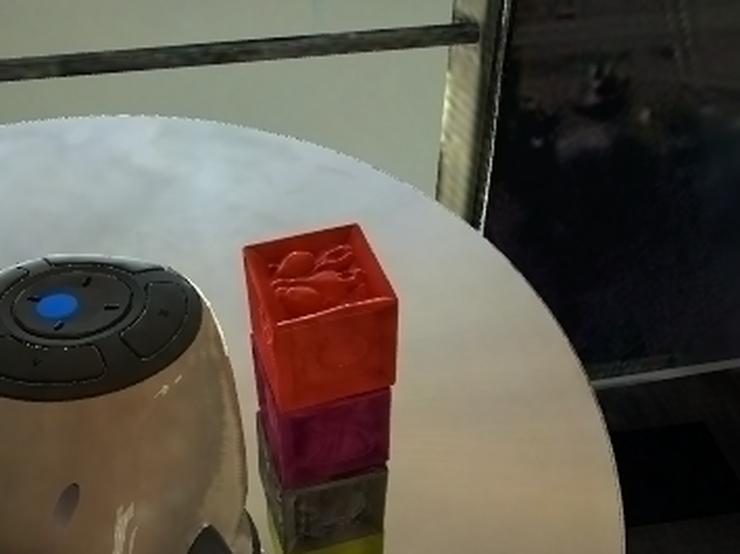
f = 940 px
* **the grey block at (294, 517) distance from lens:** 463 mm
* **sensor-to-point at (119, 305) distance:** 246 mm
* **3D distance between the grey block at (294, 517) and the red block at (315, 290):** 132 mm
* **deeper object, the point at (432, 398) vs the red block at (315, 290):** The point at (432, 398)
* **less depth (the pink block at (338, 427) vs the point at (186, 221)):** The pink block at (338, 427)
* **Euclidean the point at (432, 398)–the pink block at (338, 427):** 348 mm
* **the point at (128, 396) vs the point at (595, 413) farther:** The point at (595, 413)
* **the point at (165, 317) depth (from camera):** 243 mm
